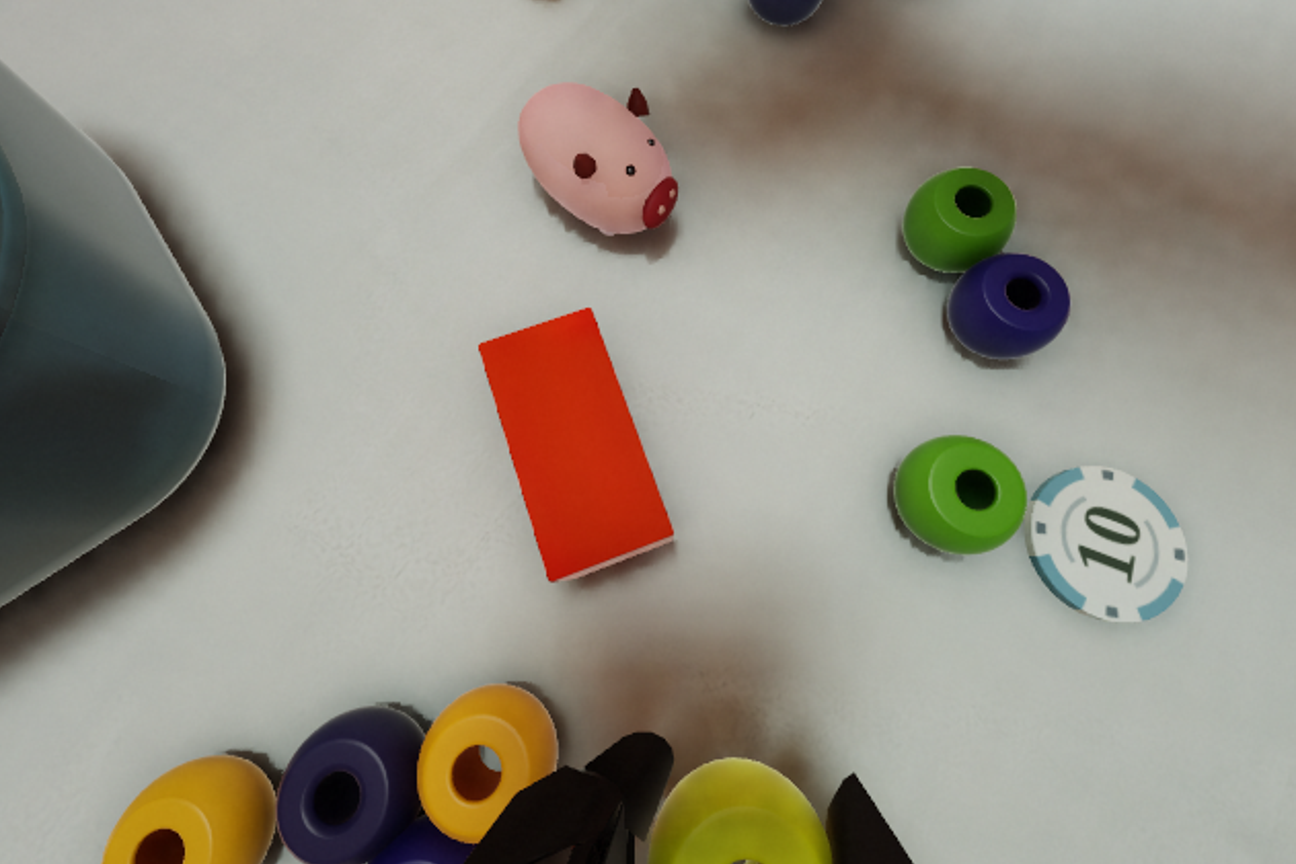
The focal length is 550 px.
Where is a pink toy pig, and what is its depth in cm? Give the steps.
Position in the image: (574, 152)
Opposite edges: (567, 82), (625, 233)
Apparent span = √((625 - 567)² + (233 - 82)²) = 162 px
True span ≈ 4.5 cm
Depth = focal length · true span / apparent span = 550 · 4.5 / 162 = 15.3 cm
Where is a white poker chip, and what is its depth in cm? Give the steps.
Position in the image: (1116, 573)
Opposite edges: (1025, 544), (1185, 544)
Apparent span = 1185 - 1025 = 160 px
True span ≈ 4.2 cm
Depth = focal length · true span / apparent span = 550 · 4.2 / 160 = 14.4 cm
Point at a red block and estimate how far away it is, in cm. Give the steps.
Position in the image: (600, 489)
Opposite edges: (534, 325), (613, 564)
Apparent span = √((613 - 534)² + (564 - 325)²) = 252 px
True span ≈ 6.0 cm
Depth = focal length · true span / apparent span = 550 · 6.0 / 252 = 13.1 cm
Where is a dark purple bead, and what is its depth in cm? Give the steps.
Position in the image: (354, 793)
Opposite edges: (306, 740), (400, 835)
Apparent span = √((400 - 306)² + (835 - 740)²) = 134 px
True span ≈ 2.9 cm
Depth = focal length · true span / apparent span = 550 · 2.9 / 134 = 11.9 cm
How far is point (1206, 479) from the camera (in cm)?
15.5
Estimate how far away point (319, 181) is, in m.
0.182
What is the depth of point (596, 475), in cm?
12.5
